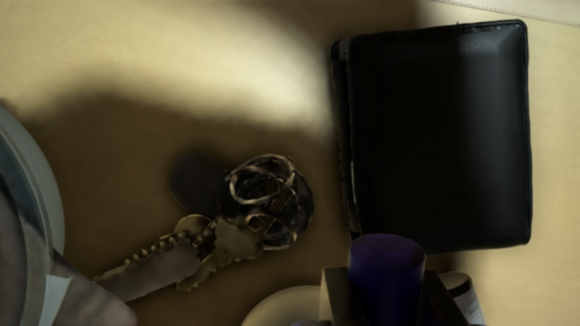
dist the keys at (234, 192) to the point at (472, 76)?
[A] 12 cm [B] 8 cm

A

Tell me if the keys at (234, 192) is nearer to the camera than 70 cm.
[A] Yes [B] No

A

What is the true 3D distance from the point at (183, 226) to the point at (492, 36)?
[A] 17 cm [B] 8 cm

A

I need to know which of the point at (492, 36) and the point at (381, 235) is farther from the camera.
[A] the point at (492, 36) [B] the point at (381, 235)

A

I'd like the distance from the camera to the point at (472, 76).
[A] 14 cm [B] 29 cm

B

What is the distance between the camera and the point at (183, 226)?
[A] 64 cm [B] 32 cm

B

